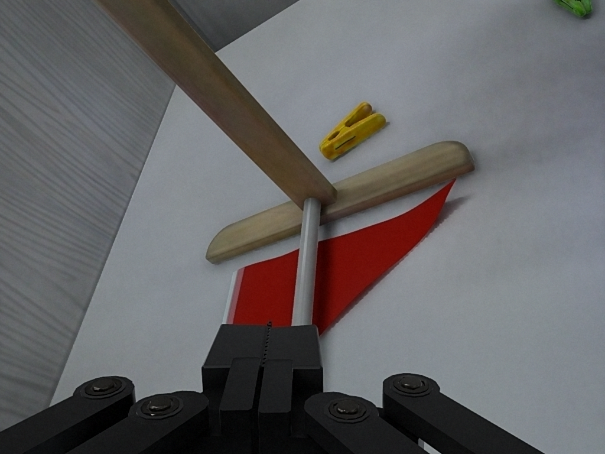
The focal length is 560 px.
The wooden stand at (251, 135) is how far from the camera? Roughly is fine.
36 cm.
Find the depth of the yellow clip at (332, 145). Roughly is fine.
44 cm.
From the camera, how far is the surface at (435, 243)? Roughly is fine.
34 cm.
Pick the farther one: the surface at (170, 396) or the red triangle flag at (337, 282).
The red triangle flag at (337, 282).
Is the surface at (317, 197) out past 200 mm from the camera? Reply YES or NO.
YES.
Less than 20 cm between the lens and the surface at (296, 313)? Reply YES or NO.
NO.
